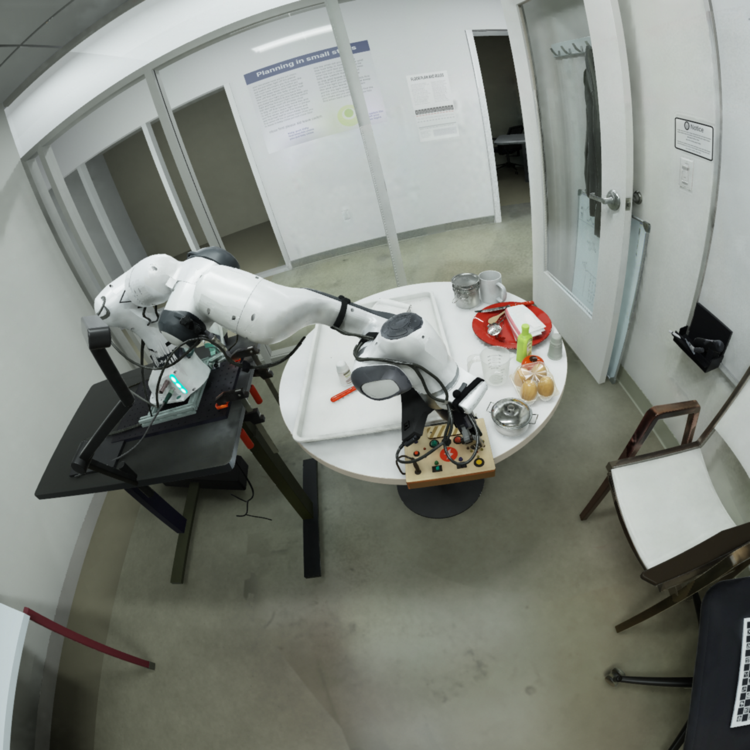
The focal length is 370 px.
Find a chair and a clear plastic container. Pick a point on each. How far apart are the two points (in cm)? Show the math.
Chair: pixel (703, 534), depth ≈ 72.8 cm
Clear plastic container: pixel (493, 356), depth ≈ 96.0 cm
Gap across the image ≈ 86.6 cm
Depth gap = 96.0 - 72.8 = 23.2 cm
Straight-line distance = √(gap across the image² + depth gap²) = √(86.6² + 23.2²) = 89.7 cm
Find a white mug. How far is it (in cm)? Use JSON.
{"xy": [490, 282], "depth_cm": 118.3}
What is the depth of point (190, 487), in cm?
178.3
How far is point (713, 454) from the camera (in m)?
1.013
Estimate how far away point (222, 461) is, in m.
0.813
